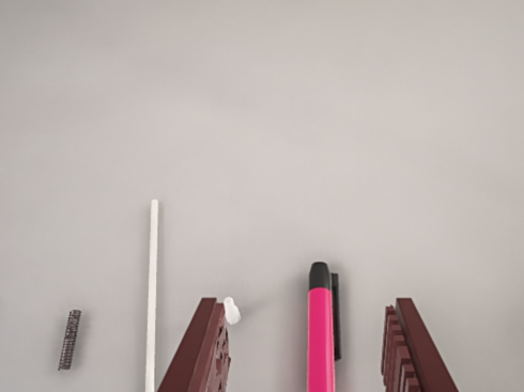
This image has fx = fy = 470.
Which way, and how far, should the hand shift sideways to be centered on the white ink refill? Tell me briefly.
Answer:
Approximately 7.0 cm left.
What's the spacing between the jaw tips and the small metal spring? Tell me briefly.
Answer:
11.2 cm away.
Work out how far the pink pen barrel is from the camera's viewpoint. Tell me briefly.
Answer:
Looks like 17.4 cm.
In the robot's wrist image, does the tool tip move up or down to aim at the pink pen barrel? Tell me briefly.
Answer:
Down, as the camera sees it.
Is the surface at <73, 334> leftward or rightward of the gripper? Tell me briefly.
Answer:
left
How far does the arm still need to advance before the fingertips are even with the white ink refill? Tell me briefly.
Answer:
The white ink refill: 10.5 cm.
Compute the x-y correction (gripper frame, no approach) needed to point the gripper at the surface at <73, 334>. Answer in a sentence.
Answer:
It's 9.2 cm left and 3.9 cm down.
